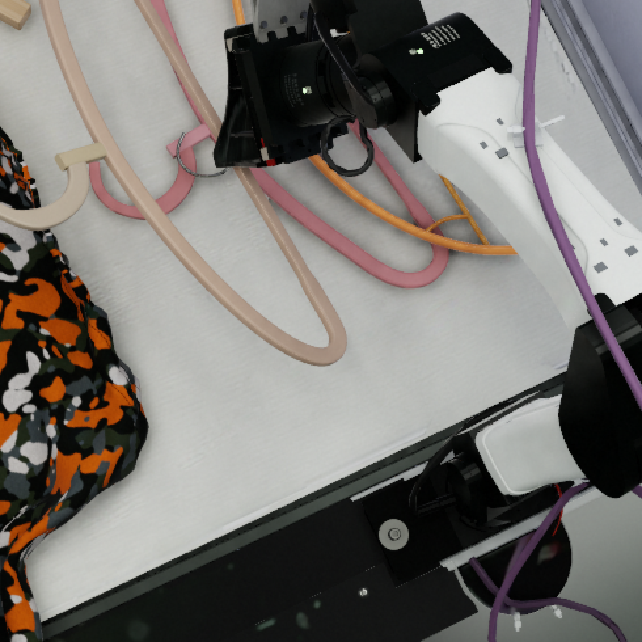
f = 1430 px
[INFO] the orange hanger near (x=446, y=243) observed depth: 1.209 m
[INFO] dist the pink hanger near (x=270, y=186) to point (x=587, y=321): 0.502 m
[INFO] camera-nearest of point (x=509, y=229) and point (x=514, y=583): point (x=509, y=229)
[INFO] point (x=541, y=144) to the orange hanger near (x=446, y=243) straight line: 0.390 m
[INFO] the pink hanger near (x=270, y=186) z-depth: 1.207 m
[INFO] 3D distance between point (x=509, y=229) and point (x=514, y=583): 0.438 m
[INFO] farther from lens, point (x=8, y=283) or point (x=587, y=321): point (x=8, y=283)
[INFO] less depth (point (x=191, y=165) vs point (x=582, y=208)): point (x=582, y=208)
